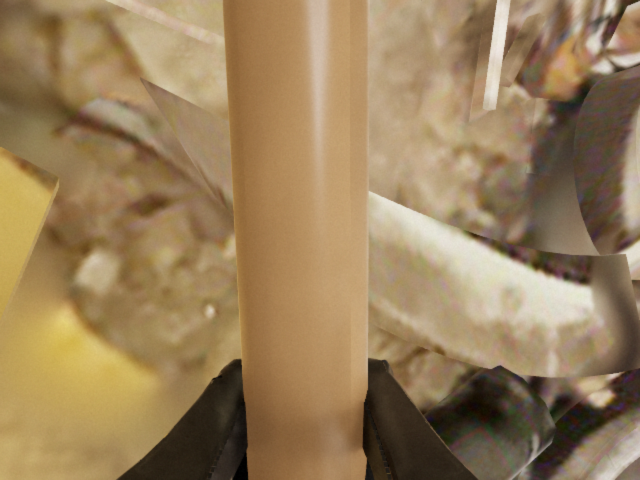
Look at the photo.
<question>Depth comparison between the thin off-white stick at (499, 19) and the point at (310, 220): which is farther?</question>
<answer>the thin off-white stick at (499, 19)</answer>
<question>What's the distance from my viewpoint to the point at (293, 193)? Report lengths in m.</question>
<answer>0.068 metres</answer>
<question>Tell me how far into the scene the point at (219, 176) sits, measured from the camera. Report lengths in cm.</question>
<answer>17.8 centimetres</answer>
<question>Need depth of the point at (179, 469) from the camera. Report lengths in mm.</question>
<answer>64 millimetres</answer>
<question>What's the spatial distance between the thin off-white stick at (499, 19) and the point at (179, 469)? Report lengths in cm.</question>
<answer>20.3 centimetres</answer>
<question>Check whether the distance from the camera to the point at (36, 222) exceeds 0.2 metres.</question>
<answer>nope</answer>
